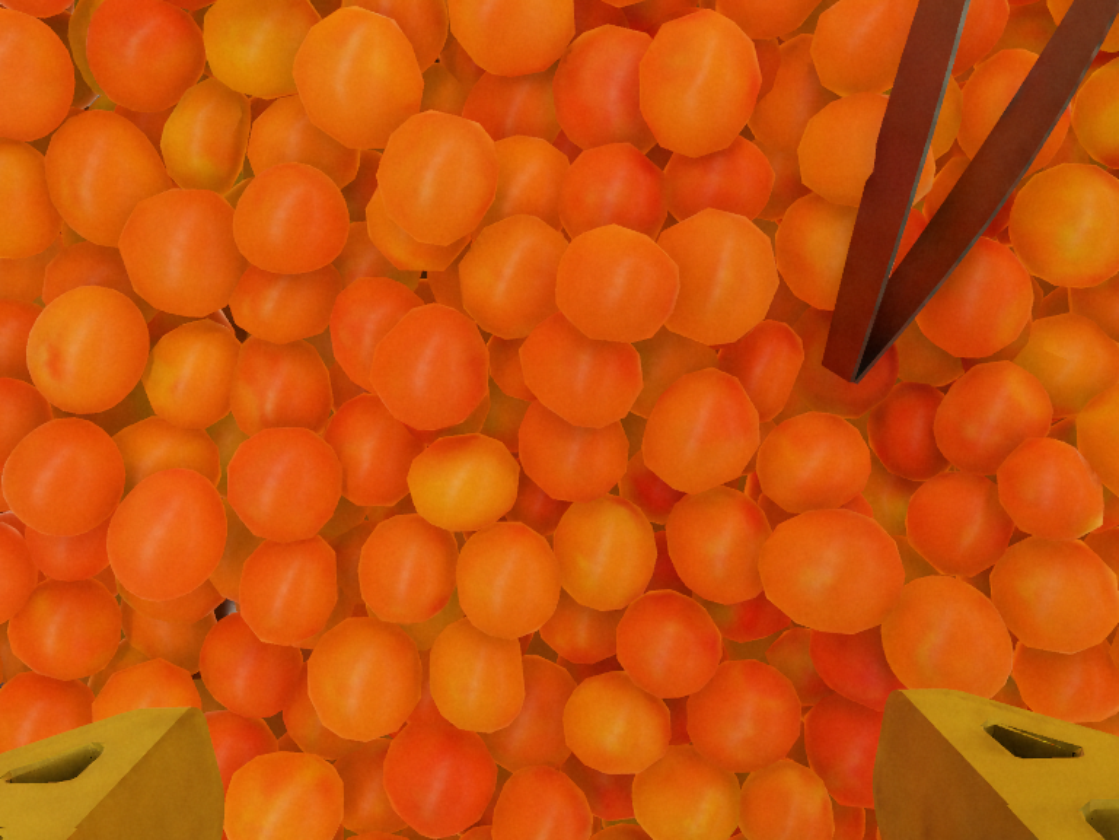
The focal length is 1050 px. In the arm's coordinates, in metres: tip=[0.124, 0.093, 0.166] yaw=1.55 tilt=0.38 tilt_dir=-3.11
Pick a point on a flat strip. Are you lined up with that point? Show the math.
Flat strip: pixel (873, 325)
Going straight down, the gripper lands at: (564, 446)
Error right in the image: about 0.075 m
Error up in the image: about 0.029 m
Image right, in the arm's axes = (cos(yaw), sin(yaw)) = (cos(1.55), sin(1.55)) = (0.021, 1.000)
Image up, in the arm's axes = (-sin(yaw), cos(yaw)) = (-1.000, 0.021)
Move = error right * image right + error up * image up = 0.075 * (0.021, 1.000) + 0.029 * (-1.000, 0.021) = (-0.027, 0.076) m
Target = tip + move = (0.124, 0.093) + (-0.027, 0.076) = (0.097, 0.169) m
Distance to move = sqrt((-0.027)^2 + 0.076^2) = 0.081 m
Lined up (within 0.02 m)? 0.081 >= 0.02, so no
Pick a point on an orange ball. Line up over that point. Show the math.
Orange ball: pixel (947, 639)
Going straight down, the gripper lands at: (564, 446)
Error right in the image: about 0.090 m
Error up in the image: about -0.044 m
Image right, in the arm's axes = (cos(yaw), sin(yaw)) = (cos(1.55), sin(1.55)) = (0.021, 1.000)
Image up, in the arm's axes = (-sin(yaw), cos(yaw)) = (-1.000, 0.021)
Move = error right * image right + error up * image up = 0.090 * (0.021, 1.000) + (-0.044) * (-1.000, 0.021) = (0.046, 0.089) m
Target = tip + move = (0.124, 0.093) + (0.046, 0.089) = (0.170, 0.182) m
Distance to move = sqrt(0.046^2 + 0.089^2) = 0.100 m
Lined up to begin with (within 0.02 m)? 0.100 >= 0.02, so no
